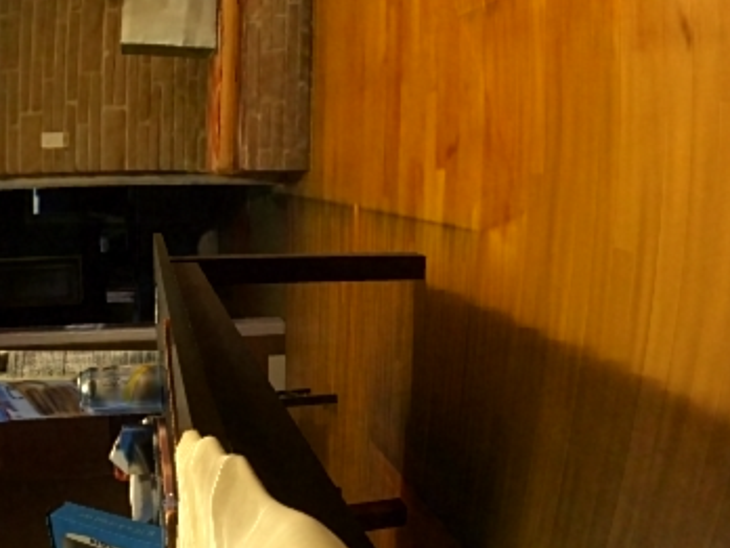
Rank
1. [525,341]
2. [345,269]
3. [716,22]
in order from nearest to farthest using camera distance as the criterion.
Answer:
[716,22]
[525,341]
[345,269]

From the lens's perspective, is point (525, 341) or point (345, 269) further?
point (345, 269)

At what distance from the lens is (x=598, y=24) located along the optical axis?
1.06 meters

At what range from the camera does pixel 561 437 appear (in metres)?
1.21

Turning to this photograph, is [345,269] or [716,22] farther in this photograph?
[345,269]

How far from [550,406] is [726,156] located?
0.63 metres

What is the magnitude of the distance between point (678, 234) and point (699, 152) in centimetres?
13.3

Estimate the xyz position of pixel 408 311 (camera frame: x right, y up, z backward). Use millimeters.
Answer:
(132, -115, -1942)

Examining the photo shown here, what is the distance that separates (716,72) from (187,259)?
1.27 m

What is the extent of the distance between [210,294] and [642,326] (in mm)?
783

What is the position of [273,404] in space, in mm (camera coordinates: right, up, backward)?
(-93, -133, -633)

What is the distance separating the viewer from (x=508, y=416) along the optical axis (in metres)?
1.40

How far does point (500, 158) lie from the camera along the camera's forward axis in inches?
56.03

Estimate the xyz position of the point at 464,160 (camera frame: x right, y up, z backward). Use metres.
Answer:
(0.254, 0.287, -1.583)

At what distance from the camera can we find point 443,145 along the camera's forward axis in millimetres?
1688

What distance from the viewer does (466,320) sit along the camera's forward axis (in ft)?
5.22

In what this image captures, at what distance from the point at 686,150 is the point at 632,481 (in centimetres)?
56.1

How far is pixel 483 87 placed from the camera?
147.5 cm

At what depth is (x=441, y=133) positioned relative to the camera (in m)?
1.70

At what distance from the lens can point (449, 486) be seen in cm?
166.7

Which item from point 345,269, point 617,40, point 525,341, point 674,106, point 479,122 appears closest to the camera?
point 674,106

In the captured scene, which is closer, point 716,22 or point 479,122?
point 716,22

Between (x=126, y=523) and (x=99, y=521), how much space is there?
0.03 meters
